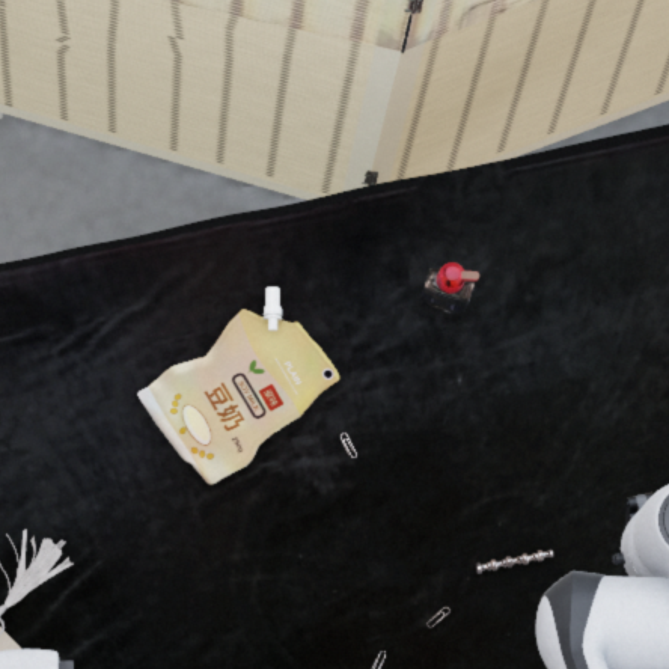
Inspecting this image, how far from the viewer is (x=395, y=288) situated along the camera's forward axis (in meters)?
3.24

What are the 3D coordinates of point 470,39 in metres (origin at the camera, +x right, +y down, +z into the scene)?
(0.152, -0.330, 3.447)

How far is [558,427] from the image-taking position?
3.22 metres

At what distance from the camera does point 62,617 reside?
3.15 meters

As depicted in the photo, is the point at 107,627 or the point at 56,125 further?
the point at 56,125

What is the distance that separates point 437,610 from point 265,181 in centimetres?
94.5

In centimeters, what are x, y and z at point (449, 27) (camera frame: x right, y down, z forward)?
(12.6, -33.6, 337.0)

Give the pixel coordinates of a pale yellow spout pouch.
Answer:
(240, 381)

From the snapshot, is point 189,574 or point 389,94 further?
point 389,94

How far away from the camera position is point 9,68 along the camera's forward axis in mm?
3820

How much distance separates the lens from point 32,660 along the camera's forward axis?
291.5 centimetres

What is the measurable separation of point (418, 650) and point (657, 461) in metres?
0.32

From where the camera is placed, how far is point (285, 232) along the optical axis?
325.1 centimetres

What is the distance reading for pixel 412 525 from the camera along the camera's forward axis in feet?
10.47

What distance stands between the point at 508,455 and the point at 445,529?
10.3 cm

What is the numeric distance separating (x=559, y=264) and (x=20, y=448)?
60.1cm

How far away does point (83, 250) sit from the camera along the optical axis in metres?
3.24

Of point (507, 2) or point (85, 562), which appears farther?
point (507, 2)
